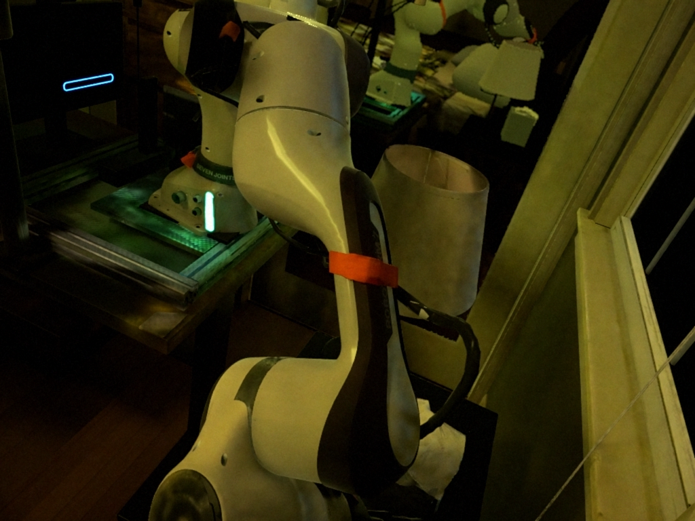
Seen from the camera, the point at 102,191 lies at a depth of 43.5 in.
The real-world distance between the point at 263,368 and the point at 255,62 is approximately 10.9 in.
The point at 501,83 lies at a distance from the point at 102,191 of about 39.9 in.
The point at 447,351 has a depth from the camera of 69.5 in.
